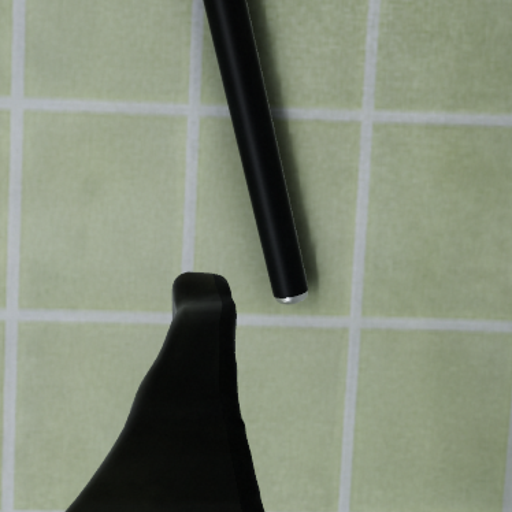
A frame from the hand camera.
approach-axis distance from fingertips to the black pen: 8.4 centimeters
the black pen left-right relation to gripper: left
